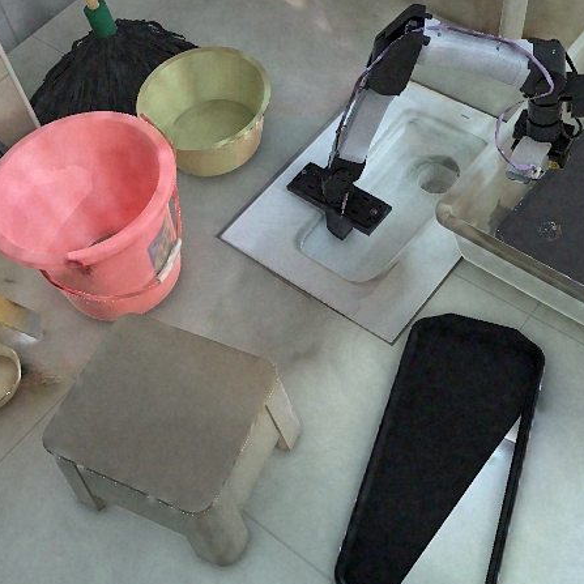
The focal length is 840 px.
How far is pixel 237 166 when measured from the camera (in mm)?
1795

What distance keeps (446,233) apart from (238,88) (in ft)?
1.908

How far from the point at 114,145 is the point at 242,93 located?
0.402 m

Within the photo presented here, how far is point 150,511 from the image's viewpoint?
1.293 metres

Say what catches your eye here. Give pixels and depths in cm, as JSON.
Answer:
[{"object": "olive tub", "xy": [218, 124], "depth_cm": 188.3}, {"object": "long black tray", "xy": [439, 374], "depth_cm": 149.4}, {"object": "small stool", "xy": [171, 421], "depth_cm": 126.9}, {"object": "pink plastic bucket", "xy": [102, 156], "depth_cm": 161.0}]

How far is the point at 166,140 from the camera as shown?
1.518m

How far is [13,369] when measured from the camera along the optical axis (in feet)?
5.221

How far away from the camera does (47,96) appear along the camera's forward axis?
1857 millimetres

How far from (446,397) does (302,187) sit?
53.5 centimetres

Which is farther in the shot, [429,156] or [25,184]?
[429,156]

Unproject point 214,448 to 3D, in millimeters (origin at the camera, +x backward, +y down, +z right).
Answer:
(-1237, 232, -114)

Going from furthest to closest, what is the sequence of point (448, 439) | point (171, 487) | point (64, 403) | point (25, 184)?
point (25, 184) > point (448, 439) > point (64, 403) > point (171, 487)

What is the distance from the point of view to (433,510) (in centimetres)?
136.7

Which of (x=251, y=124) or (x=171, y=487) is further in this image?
(x=251, y=124)

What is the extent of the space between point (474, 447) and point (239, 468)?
1.362 feet

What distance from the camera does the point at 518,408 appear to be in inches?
56.97

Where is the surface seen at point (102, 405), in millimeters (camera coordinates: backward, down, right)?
(-1296, 176, -294)

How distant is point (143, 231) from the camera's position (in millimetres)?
1390
